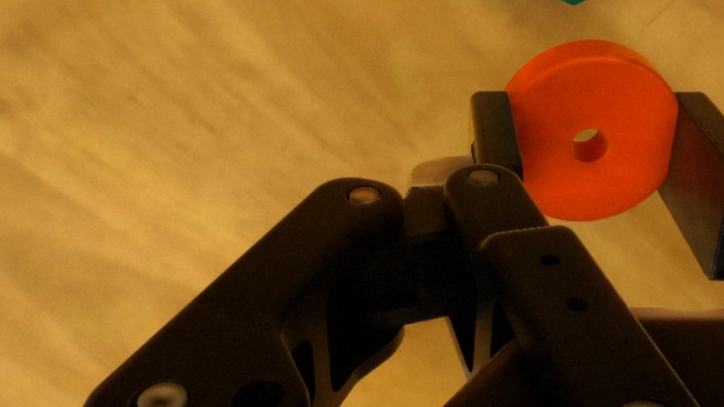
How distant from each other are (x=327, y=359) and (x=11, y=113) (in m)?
0.18

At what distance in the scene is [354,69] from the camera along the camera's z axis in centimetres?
23.7

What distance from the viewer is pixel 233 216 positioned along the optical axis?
10.43 inches

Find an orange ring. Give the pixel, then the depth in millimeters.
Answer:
(606,160), 161 millimeters

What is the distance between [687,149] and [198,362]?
4.07 inches

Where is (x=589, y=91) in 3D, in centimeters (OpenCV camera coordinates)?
(4.4, -2.1, 15.4)

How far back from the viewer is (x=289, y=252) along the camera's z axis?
10.6cm

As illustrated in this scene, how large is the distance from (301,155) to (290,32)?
0.04 m

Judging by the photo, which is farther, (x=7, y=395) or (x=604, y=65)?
(x=7, y=395)

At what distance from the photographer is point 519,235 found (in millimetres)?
100

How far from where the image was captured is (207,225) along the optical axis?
0.27 m

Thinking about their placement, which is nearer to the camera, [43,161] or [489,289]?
[489,289]

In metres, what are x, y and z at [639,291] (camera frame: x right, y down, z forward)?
(0.093, 0.030, 0.269)

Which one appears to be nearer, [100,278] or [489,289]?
[489,289]

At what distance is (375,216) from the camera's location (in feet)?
0.37

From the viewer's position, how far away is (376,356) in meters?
0.12

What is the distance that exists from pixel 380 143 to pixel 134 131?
0.08 meters

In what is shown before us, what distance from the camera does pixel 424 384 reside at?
296 mm
